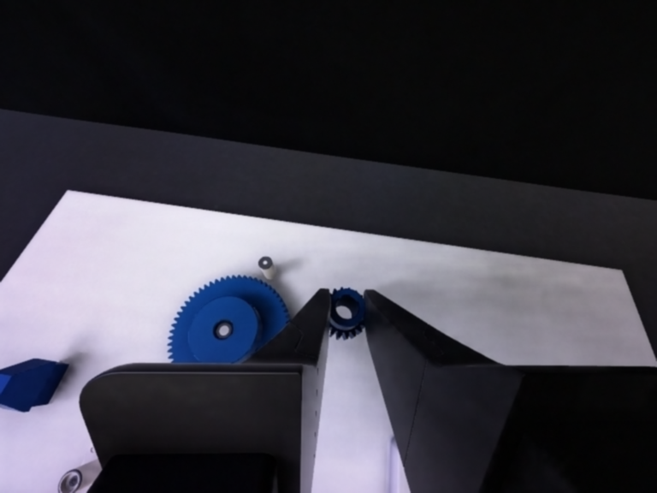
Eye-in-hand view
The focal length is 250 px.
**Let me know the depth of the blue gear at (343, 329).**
10.8 cm.

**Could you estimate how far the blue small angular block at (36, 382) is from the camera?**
11.5 cm.

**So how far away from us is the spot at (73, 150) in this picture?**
20.0 cm.

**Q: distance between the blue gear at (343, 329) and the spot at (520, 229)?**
16.4 cm.

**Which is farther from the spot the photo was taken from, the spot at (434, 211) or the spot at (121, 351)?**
The spot at (434, 211).

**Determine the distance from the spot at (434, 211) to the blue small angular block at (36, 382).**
24.3 cm.

